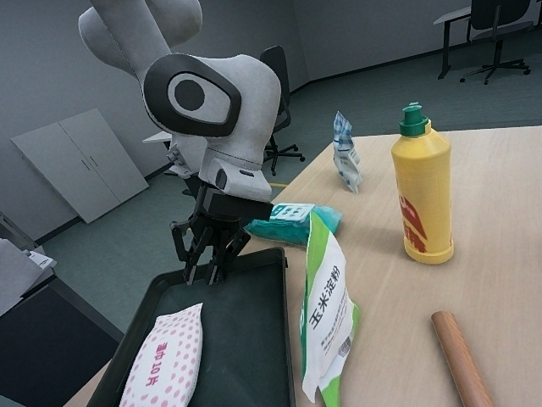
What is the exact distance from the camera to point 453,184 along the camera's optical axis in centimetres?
49.1

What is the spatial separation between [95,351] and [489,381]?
619 mm

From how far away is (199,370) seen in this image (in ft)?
1.11

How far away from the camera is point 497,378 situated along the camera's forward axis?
24.0 cm

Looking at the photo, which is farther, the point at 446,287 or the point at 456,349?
the point at 446,287

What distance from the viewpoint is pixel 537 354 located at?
9.63 inches

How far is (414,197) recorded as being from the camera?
0.31 m

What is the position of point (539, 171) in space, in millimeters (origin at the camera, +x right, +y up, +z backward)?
(501, 59, -446)

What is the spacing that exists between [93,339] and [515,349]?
0.65 m

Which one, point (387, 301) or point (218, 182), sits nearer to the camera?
point (218, 182)

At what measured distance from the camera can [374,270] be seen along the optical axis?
0.38 metres

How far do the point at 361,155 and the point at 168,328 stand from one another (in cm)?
65.3

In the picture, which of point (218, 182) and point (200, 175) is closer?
point (218, 182)

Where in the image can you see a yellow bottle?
(417, 156)

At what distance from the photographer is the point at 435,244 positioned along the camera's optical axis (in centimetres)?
34.0

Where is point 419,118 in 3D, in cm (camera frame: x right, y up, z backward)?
(16.7, 9.5, -26.8)

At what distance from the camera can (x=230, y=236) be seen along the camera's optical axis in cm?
39.5

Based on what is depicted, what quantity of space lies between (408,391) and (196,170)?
1.904 ft

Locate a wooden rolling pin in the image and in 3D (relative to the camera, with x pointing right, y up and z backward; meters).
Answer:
(461, 361), at (0.192, -0.159, -0.240)
